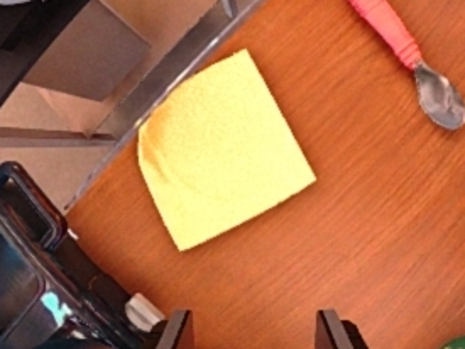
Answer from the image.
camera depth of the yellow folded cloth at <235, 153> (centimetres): 26
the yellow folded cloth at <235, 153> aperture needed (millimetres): 104
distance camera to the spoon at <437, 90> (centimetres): 27
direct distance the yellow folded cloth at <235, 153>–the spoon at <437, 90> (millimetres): 153
